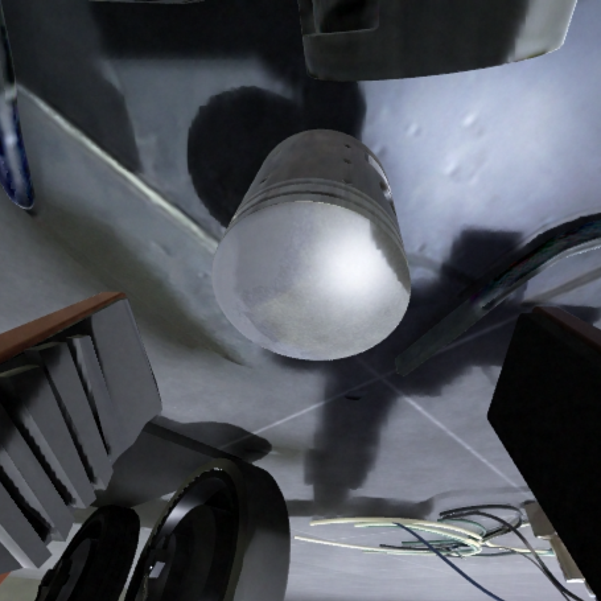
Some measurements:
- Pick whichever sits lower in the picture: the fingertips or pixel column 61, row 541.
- Pixel column 61, row 541 is lower in the picture.
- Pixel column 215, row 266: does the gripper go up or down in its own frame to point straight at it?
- You'd move up.
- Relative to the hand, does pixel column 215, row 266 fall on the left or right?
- The answer is left.
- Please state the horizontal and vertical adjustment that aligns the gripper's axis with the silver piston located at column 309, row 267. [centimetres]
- Go 0.5 cm left and 1.4 cm up.
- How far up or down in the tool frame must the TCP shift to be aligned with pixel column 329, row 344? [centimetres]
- You'd move 1.2 cm down.
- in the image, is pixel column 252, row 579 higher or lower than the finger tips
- Pixel column 252, row 579 is lower in the image.
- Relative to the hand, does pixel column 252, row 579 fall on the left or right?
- The answer is left.
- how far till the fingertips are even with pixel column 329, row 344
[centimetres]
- Around 3.1 cm to go.
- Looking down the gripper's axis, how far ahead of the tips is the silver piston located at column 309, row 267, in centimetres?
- About 2.1 cm along the axis.
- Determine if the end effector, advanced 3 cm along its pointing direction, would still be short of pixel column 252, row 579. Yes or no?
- Yes.
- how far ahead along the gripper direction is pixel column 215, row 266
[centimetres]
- About 2.6 cm along the axis.
